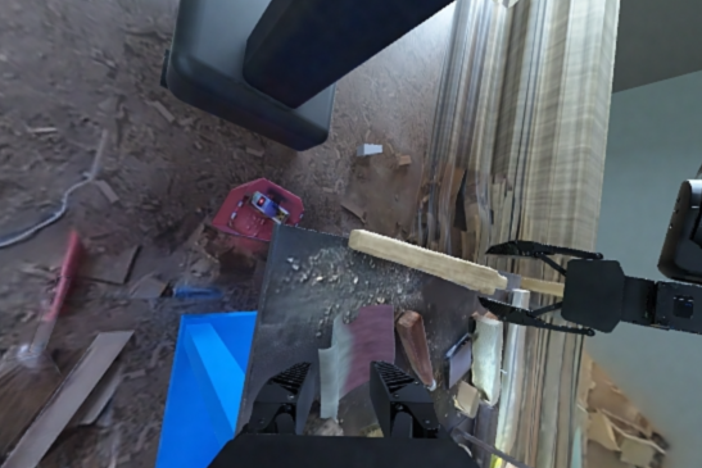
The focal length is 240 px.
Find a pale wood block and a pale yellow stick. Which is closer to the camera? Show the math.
Pale wood block: pixel (487, 349), depth ≈ 46.2 cm
Pale yellow stick: pixel (411, 253), depth ≈ 30.1 cm
Comparison: 30.1 < 46.2
Closer to the camera: pale yellow stick
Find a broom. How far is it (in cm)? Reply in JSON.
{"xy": [32, 382], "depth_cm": 60.4}
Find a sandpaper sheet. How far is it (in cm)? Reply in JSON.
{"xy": [349, 348], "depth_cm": 26.2}
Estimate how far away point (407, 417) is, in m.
0.109
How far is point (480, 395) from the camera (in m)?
0.480
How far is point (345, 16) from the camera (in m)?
0.419
